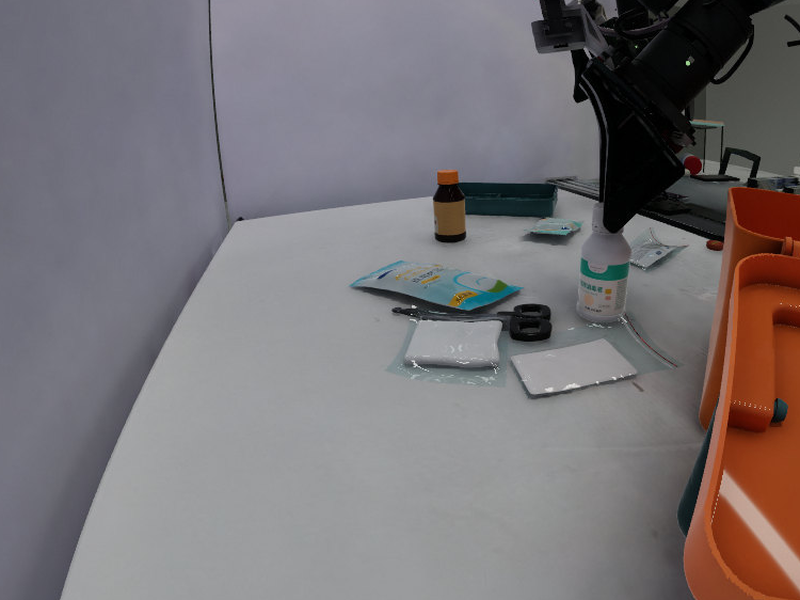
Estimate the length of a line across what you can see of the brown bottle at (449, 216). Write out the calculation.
Actual size: about 8.0 cm
Endpoints: (448, 184), (450, 243)
Apparent size = sqrt((450 - 448)^2 + (243 - 184)^2) = 59 px
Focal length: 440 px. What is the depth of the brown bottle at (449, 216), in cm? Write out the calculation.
Distance = focal length * actual size / apparent size = 440 * 8.0 / 59 = 59.7 cm
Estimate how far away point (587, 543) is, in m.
0.162
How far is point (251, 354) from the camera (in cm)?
34.3
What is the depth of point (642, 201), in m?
0.303
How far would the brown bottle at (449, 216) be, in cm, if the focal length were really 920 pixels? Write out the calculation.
Distance = focal length * actual size / apparent size = 920 * 8.0 / 59 = 124.7 cm
